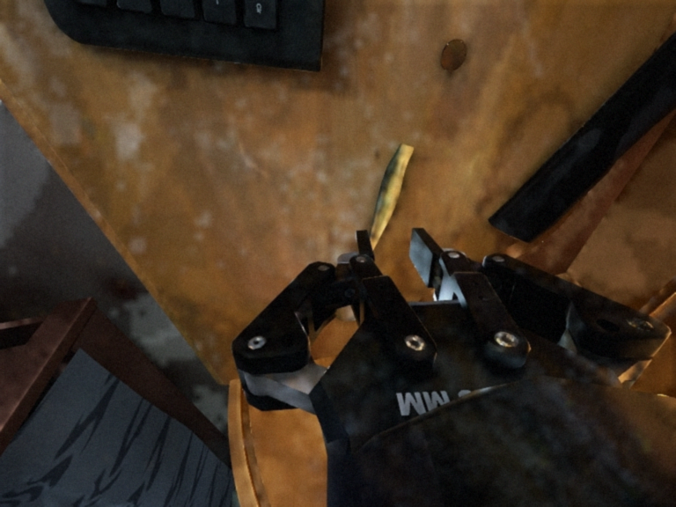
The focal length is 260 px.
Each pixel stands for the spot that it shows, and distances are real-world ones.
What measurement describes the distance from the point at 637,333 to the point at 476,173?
20.2 cm

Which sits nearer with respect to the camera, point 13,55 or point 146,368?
point 13,55

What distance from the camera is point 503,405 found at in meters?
0.04

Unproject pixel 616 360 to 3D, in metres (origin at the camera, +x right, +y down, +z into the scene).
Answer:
(0.086, 0.033, 0.080)

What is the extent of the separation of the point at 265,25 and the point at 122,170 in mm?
136

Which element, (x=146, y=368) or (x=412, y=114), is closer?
(x=412, y=114)

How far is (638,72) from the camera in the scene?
0.663 feet

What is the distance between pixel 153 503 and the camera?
125.1cm

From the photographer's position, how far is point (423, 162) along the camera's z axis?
22.9 centimetres

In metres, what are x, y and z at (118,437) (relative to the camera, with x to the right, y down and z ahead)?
(-0.897, 0.753, 1.068)

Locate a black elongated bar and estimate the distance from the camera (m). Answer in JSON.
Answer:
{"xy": [624, 125], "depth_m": 0.216}

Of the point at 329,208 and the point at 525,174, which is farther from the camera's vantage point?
the point at 525,174

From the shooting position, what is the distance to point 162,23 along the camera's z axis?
0.13m

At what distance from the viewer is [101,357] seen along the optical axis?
3.469ft

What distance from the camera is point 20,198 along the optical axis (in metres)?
0.81

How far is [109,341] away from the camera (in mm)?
1112

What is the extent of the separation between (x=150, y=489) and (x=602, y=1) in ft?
6.47
